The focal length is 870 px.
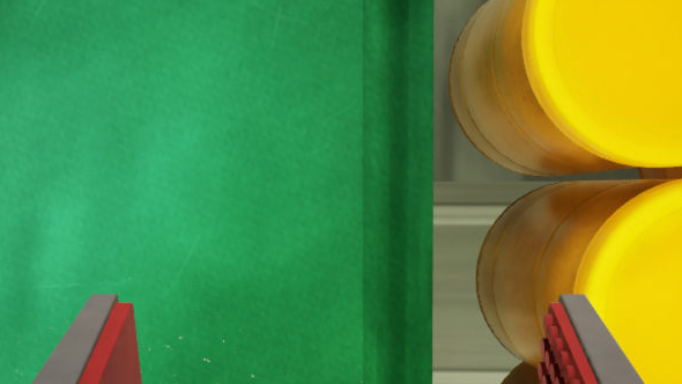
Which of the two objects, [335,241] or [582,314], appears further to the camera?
[335,241]

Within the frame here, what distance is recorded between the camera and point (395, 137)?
281 millimetres

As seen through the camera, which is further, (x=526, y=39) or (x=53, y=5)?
(x=53, y=5)

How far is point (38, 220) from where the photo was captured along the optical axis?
0.30 meters

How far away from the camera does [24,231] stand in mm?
299

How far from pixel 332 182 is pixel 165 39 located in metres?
0.07

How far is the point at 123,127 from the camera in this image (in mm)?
296

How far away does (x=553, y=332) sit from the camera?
15.0 cm

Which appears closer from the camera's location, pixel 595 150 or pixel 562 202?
pixel 595 150

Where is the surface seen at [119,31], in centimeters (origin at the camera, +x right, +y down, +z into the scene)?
(-7.5, -5.4, 29.4)

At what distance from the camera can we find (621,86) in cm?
18.4

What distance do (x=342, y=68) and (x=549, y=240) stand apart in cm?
10.2

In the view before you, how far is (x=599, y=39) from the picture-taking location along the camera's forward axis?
183 millimetres

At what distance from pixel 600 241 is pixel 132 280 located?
17.0 centimetres

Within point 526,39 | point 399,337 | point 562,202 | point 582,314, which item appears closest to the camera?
point 582,314

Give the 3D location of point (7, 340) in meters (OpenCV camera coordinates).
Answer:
(-0.116, 0.052, 0.301)

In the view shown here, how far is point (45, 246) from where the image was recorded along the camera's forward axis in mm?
299

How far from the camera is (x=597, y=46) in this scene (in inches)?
7.22

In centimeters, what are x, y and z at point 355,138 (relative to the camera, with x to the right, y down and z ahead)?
(0.5, -1.8, 29.5)

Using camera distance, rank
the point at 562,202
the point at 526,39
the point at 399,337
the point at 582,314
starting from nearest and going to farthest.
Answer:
the point at 582,314, the point at 526,39, the point at 562,202, the point at 399,337

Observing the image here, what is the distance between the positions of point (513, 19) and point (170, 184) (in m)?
0.14

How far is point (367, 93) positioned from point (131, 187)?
0.09m

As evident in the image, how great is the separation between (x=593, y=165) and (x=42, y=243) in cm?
18.7
